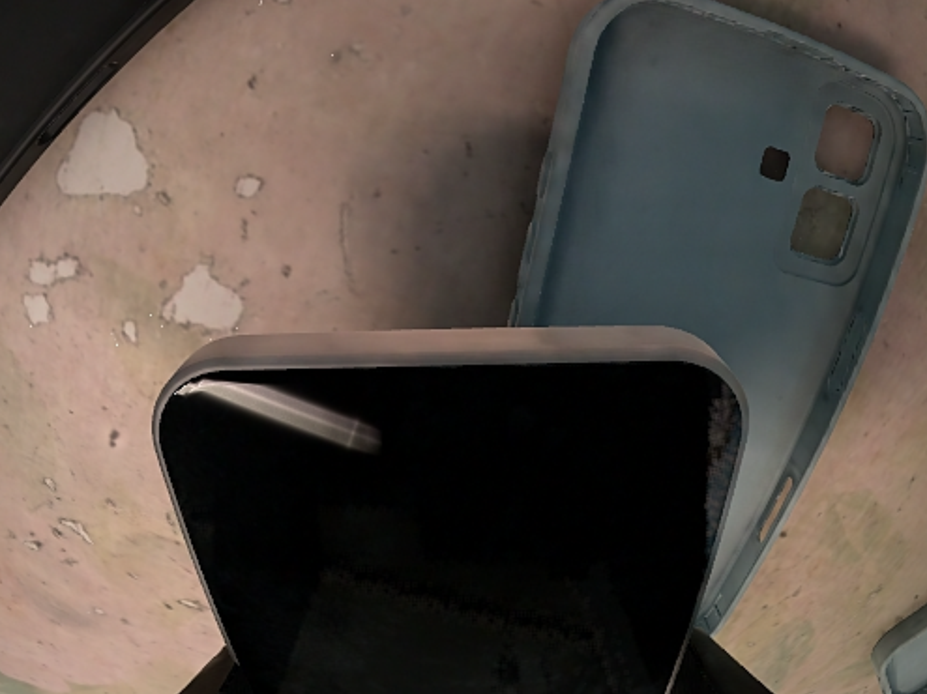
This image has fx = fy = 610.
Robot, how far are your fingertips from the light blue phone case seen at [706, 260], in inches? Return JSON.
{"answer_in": 3.4}
